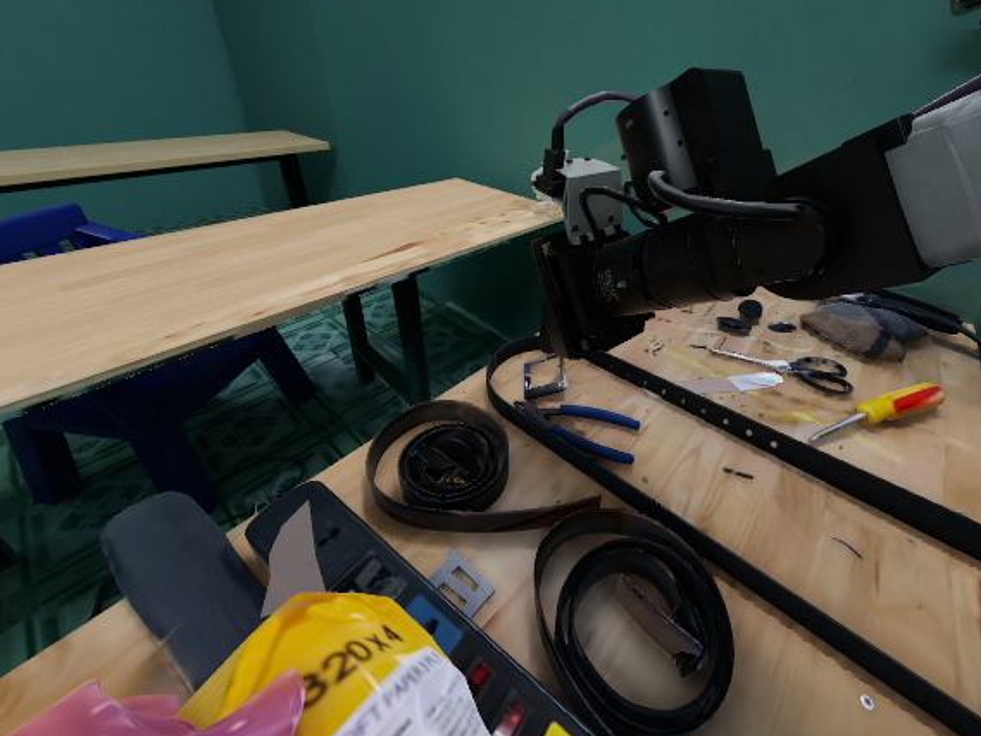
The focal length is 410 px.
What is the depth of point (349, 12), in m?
1.422
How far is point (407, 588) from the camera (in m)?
0.260
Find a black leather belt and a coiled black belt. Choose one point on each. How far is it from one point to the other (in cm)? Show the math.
Black leather belt: at (912, 688), depth ≈ 24.0 cm
Coiled black belt: at (685, 621), depth ≈ 25.2 cm
Gap across the image ≈ 13.2 cm
Depth gap = 25.2 − 24.0 = 1.2 cm
Distance = √(gap across the image² + depth gap²) = √(13.2² + 1.2²) = 13.3 cm
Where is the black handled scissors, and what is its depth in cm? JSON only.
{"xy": [774, 364], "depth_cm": 51.4}
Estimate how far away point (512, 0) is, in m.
0.973
